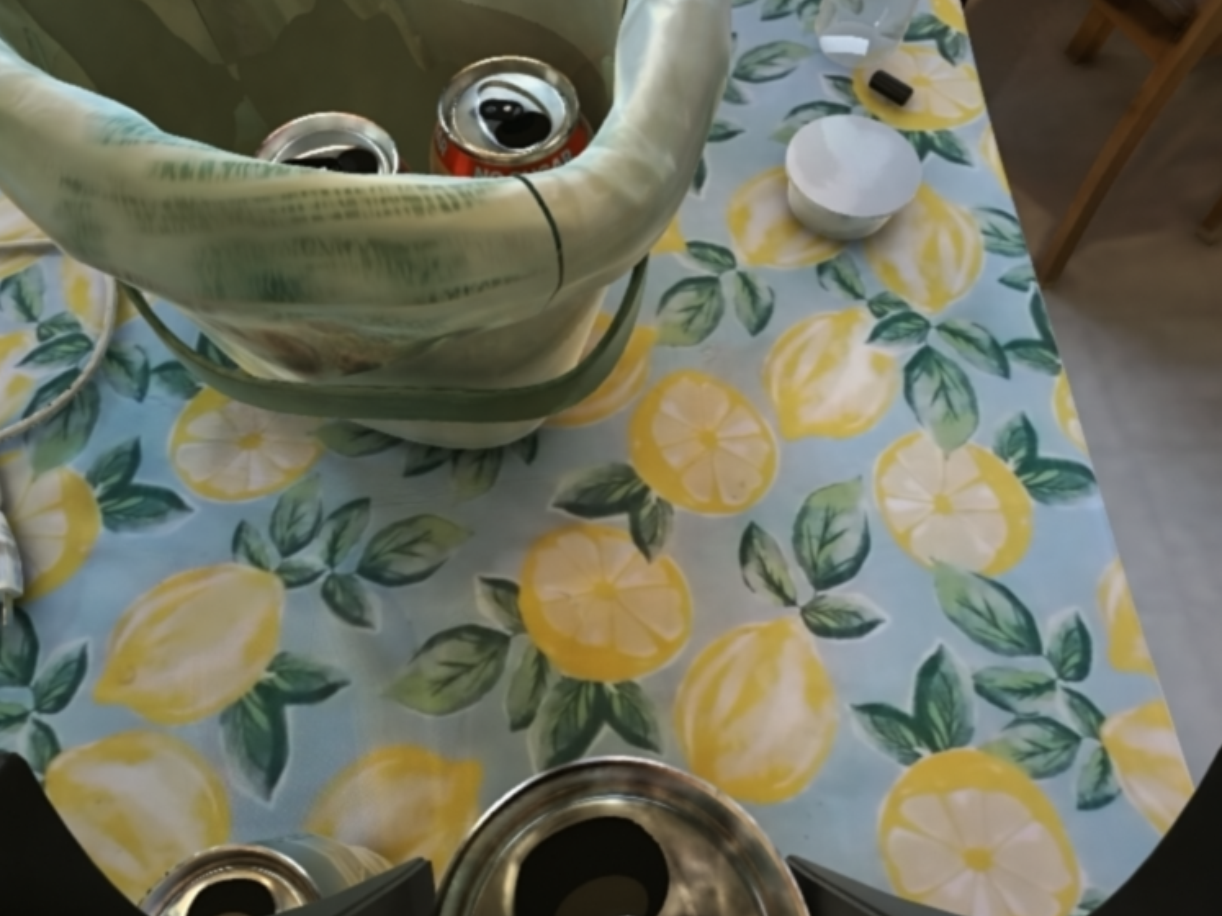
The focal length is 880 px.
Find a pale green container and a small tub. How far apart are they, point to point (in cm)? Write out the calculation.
Pale green container: at (309, 262), depth ≈ 26.0 cm
Small tub: at (874, 164), depth ≈ 48.7 cm
Offset in the image plane ≈ 26.8 cm
Depth offset = 48.7 − 26.0 = 22.7 cm
Total distance = √(offset in the image plane² + depth offset²) = √(26.8² + 22.7²) = 35.1 cm
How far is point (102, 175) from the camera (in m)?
0.262
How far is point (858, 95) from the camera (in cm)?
55.3
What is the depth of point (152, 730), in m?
0.384
